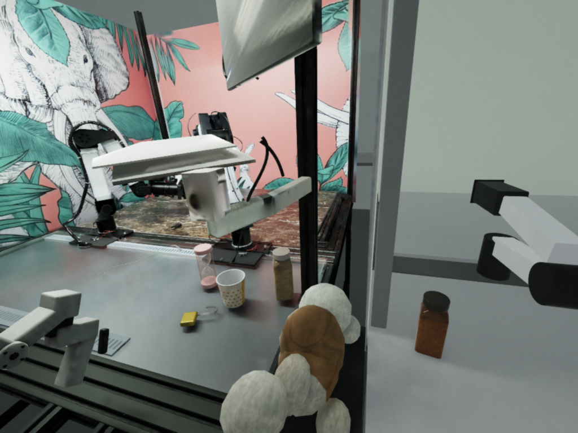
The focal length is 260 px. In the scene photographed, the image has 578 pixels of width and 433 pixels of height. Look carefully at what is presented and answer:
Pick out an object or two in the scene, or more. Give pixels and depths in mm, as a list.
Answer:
- brown plush toy (306, 332): 361 mm
- brown spice jar (435, 329): 433 mm
- tan spice jar (280, 273): 584 mm
- pink hourglass (202, 259): 642 mm
- yellow paper cup (235, 296): 586 mm

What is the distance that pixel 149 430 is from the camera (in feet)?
1.251

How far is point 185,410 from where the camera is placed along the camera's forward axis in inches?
15.64

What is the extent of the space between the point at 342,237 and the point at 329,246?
147 mm

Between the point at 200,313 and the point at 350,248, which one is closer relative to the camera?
the point at 200,313

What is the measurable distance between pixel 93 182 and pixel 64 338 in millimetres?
812

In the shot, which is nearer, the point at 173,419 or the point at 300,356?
the point at 300,356

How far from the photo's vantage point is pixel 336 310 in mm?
430

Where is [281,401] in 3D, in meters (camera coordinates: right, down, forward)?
(-0.007, 0.189, 0.264)

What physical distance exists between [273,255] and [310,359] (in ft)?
0.867

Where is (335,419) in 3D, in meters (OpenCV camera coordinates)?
(0.059, 0.259, 0.329)

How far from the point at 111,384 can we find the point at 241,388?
33.6cm

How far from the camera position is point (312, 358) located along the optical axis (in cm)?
34.8

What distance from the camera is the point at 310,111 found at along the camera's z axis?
0.416 m

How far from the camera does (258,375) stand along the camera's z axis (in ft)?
0.901

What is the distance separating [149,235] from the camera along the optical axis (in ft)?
3.375

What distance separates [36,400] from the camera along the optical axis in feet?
1.421

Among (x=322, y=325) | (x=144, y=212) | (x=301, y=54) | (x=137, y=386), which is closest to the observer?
(x=322, y=325)
